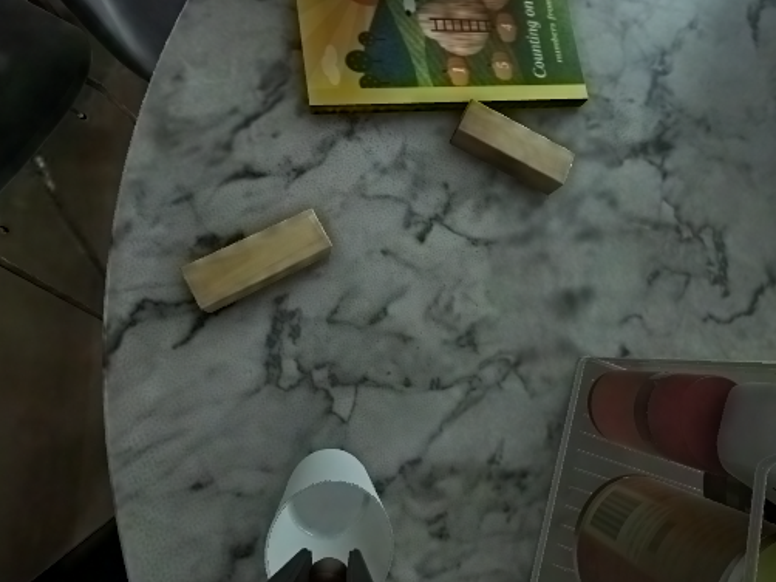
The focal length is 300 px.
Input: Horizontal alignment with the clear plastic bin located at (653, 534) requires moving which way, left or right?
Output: Right.
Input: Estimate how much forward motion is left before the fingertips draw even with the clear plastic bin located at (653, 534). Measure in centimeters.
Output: 2.9 cm.
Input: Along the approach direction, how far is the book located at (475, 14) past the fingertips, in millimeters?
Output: 193 mm.
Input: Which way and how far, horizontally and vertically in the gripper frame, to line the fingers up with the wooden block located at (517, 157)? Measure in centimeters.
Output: Right 10.6 cm, up 12.9 cm.
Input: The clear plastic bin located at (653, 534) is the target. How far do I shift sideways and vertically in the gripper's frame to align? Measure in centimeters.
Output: Right 12.7 cm, down 2.9 cm.
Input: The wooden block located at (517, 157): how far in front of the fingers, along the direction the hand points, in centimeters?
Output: 14.7 cm.
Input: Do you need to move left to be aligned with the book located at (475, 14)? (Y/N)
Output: N.
